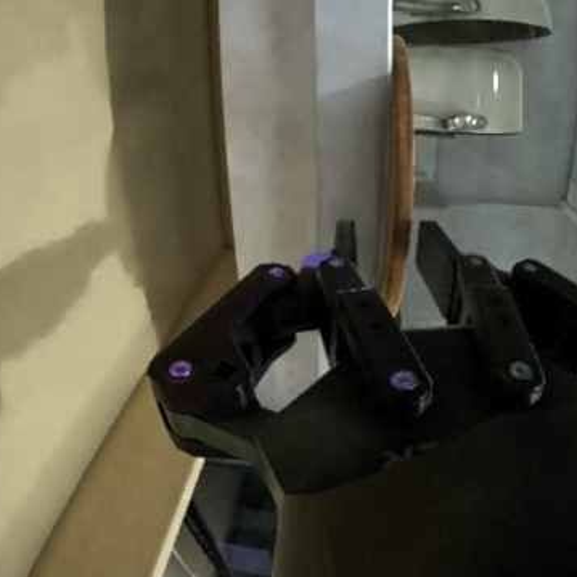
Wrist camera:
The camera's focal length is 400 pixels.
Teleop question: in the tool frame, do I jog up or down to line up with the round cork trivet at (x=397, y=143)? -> up
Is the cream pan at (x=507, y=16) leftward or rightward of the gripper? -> right
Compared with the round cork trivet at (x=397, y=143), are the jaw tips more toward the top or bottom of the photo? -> bottom
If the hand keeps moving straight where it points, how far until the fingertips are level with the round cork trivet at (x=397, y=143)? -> roughly 1.3 cm
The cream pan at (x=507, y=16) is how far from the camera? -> roughly 42.0 cm
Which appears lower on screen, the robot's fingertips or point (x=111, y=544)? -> point (x=111, y=544)
